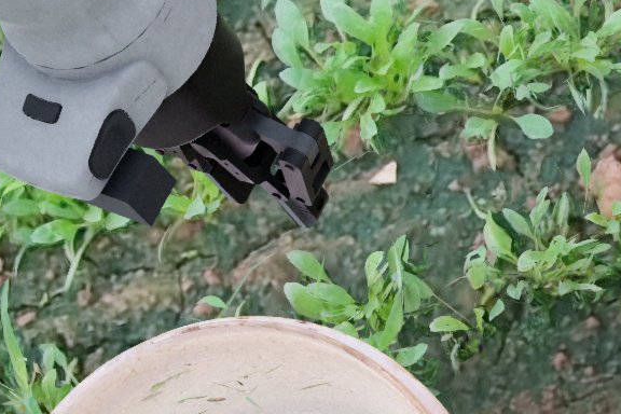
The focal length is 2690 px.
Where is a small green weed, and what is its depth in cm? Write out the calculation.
Position in the image: (535, 123)
Opposite edges: (526, 115), (547, 136)
Size in the image = √((547 − 526)² + (136 − 115)²) = 30 px
Actual size ≈ 2.0 cm
Distance = focal length × actual size / size in the image = 2690 × 2.0 / 30 = 179.3 cm
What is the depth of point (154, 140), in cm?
127.2
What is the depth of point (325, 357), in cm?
145.6
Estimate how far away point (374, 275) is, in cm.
176.8
